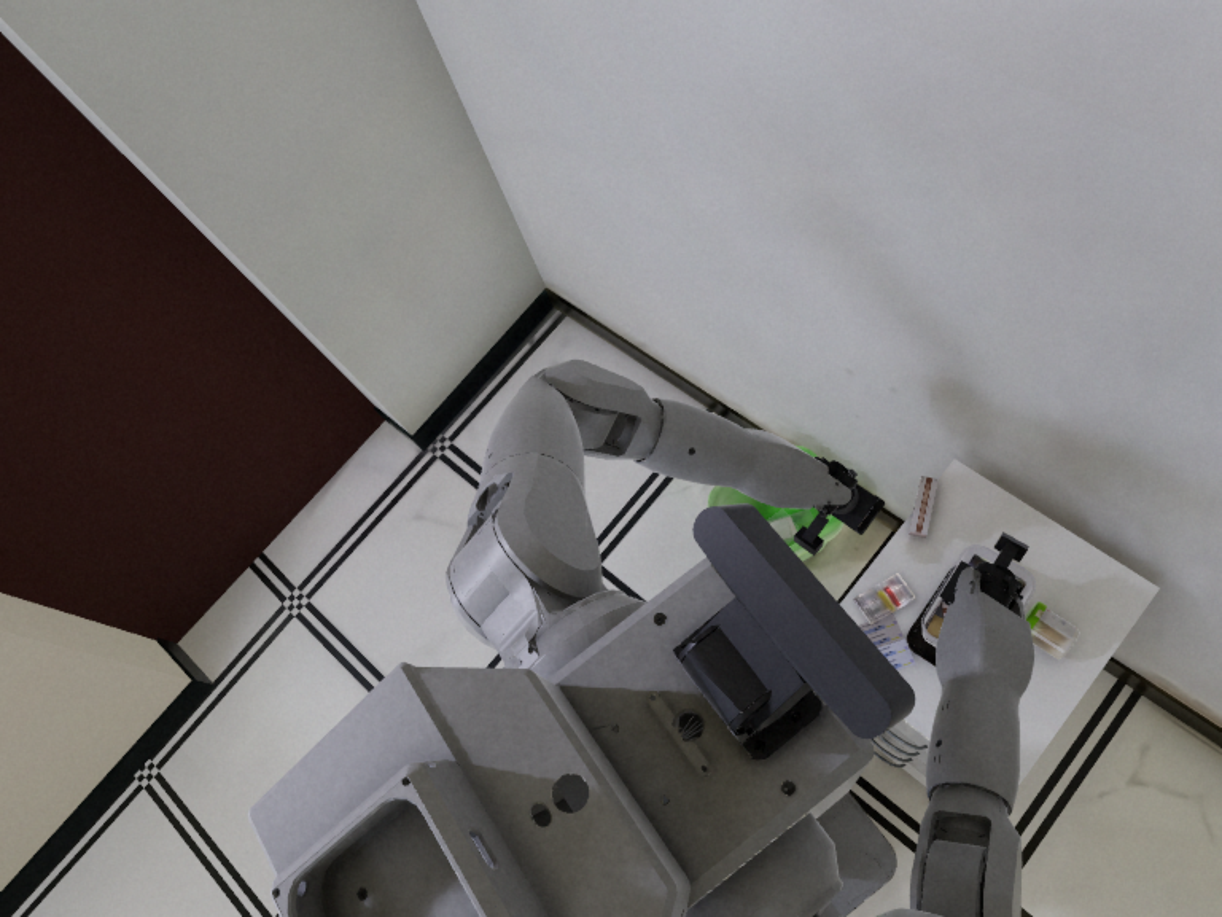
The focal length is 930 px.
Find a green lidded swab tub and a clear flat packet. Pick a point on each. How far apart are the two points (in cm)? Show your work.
Green lidded swab tub: pixel (1052, 629), depth ≈ 152.8 cm
Clear flat packet: pixel (880, 600), depth ≈ 165.7 cm
Difference across the image ≈ 24.6 cm
Depth difference = 165.7 − 152.8 = 12.9 cm
Total distance = √(difference across the image² + depth difference²) = √(24.6² + 12.9²) = 27.8 cm
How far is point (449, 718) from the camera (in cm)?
61.2
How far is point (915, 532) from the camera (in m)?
1.675
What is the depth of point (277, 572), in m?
2.655
